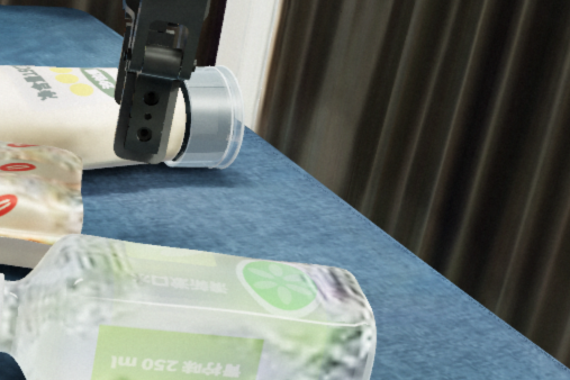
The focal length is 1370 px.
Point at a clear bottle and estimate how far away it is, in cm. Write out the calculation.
Position in the image: (242, 320)
Opposite edges: (2, 316), (374, 359)
Size in the image = sqrt((374 - 2)^2 + (359 - 316)^2) = 374 px
Actual size ≈ 13.6 cm
Depth = focal length * actual size / size in the image = 1370 * 13.6 / 374 = 49.8 cm
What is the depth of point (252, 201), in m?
0.725
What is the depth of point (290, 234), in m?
0.696
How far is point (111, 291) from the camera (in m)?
0.485
